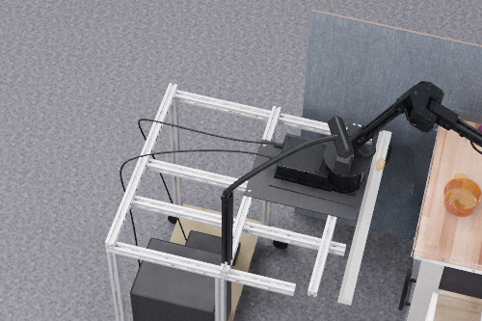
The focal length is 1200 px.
Could a parallel gripper set to 0.66ft close around the orange container? (yes/no)
Answer:
Yes.
